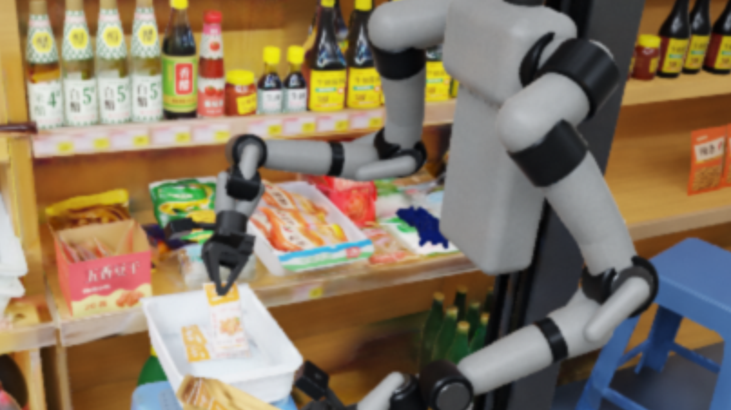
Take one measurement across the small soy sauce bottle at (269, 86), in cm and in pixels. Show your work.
True size ≈ 13.0 cm
Endpoints: (269, 47), (269, 114)
Size in the image = 114 - 47 = 67 px
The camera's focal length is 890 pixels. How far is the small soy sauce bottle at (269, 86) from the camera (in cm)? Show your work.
Distance from the camera = focal length · true size / size in the image = 890 · 13.0 / 67 = 172.7 cm
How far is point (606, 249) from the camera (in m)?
1.183
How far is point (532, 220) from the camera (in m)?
1.378
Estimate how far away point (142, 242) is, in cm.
173.1
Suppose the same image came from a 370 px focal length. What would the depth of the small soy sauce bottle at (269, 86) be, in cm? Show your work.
Distance from the camera = focal length · true size / size in the image = 370 · 13.0 / 67 = 71.8 cm
